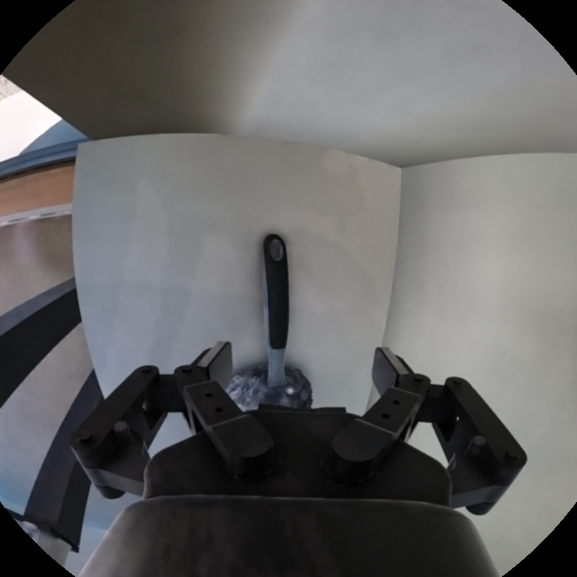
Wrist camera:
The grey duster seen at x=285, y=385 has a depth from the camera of 26.7 cm.
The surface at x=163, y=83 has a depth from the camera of 10.5 cm.
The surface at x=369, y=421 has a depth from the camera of 6.1 cm.
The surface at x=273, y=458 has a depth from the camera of 5.3 cm.
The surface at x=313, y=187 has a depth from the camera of 25.8 cm.
